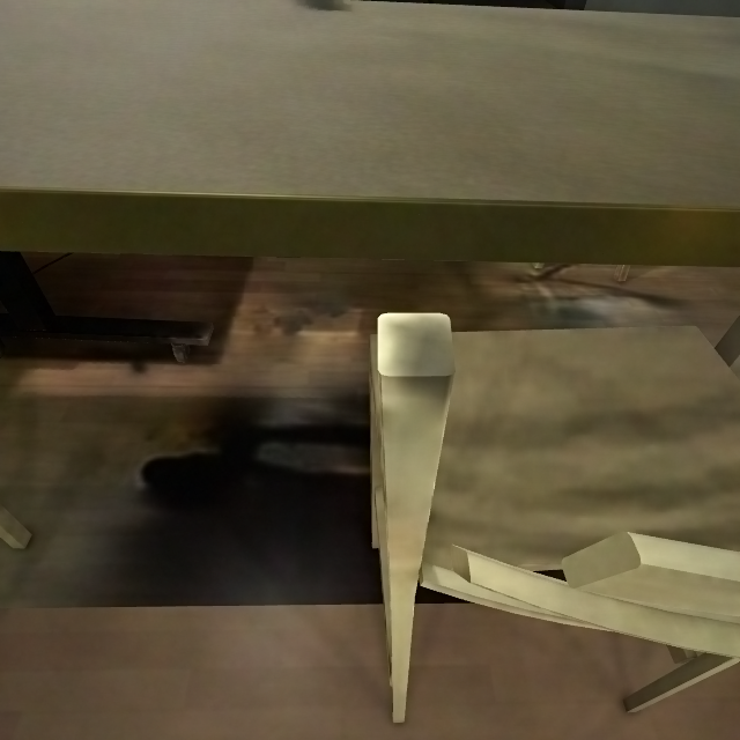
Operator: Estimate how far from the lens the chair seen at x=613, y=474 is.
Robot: 0.491 m
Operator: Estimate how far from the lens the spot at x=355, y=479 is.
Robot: 1.187 m
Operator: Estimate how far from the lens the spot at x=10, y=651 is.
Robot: 0.905 m
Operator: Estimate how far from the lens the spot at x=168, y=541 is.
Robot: 1.062 m
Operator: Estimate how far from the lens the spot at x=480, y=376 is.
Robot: 0.580 m
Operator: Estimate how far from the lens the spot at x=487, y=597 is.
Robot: 0.292 m
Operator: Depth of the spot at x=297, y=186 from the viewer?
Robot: 0.293 m
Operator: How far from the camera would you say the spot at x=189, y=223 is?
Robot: 0.294 m
